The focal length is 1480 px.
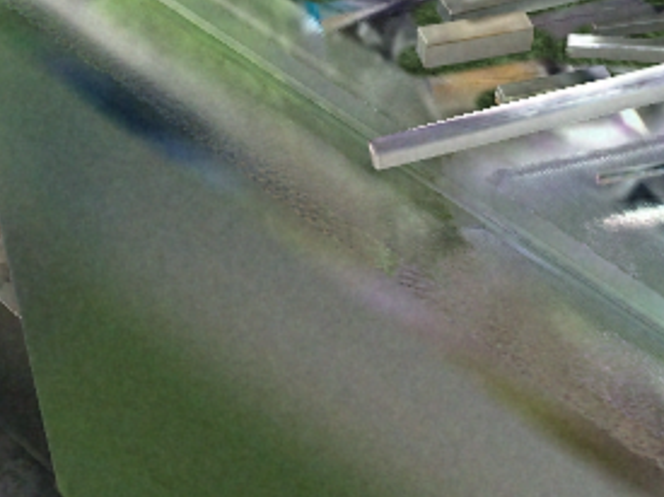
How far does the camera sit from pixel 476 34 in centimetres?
74.5

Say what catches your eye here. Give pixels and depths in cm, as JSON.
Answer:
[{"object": "long silver steel rod", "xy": [546, 112], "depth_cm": 70.7}]

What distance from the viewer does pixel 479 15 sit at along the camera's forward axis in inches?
30.41

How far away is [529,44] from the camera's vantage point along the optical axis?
0.758m

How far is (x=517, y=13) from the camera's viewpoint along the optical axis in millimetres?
758

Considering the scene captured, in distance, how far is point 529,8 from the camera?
78.2 cm

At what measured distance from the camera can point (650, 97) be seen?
0.721 meters
